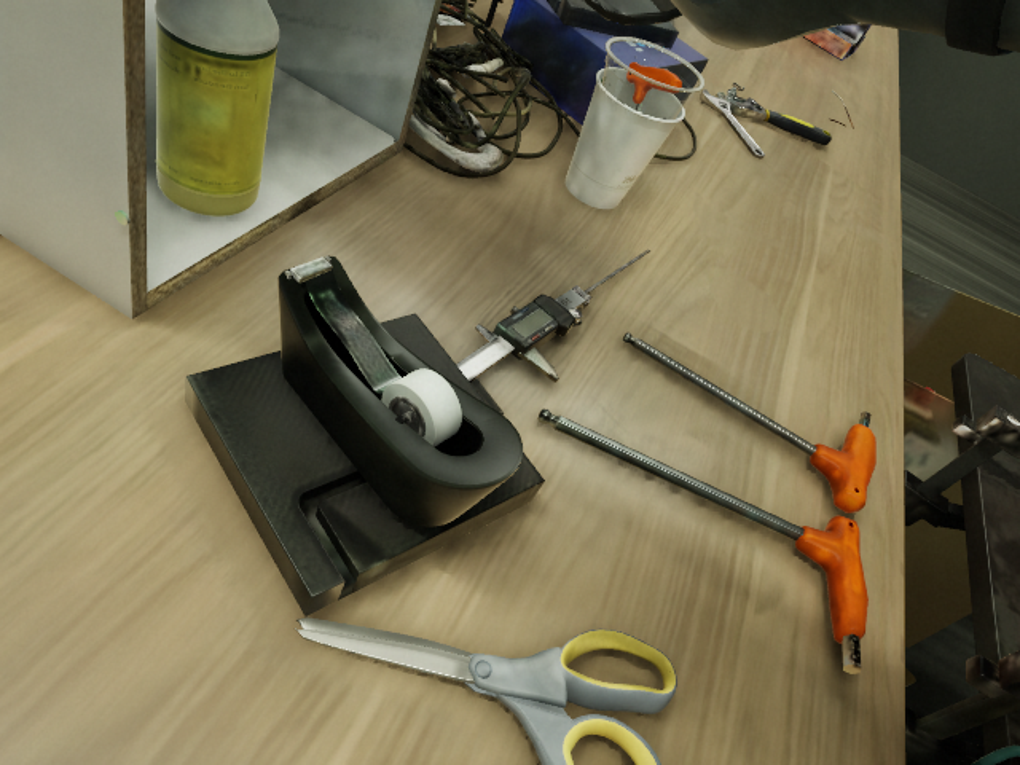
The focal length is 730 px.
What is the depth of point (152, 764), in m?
0.299
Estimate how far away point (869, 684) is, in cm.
45.1
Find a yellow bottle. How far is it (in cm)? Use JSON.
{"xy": [201, 120], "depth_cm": 44.5}
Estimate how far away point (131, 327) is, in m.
0.437
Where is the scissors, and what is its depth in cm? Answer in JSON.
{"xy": [526, 679], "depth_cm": 36.5}
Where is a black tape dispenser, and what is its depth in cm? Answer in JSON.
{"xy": [426, 474], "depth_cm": 34.1}
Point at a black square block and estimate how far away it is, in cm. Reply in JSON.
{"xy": [271, 472], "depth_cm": 37.9}
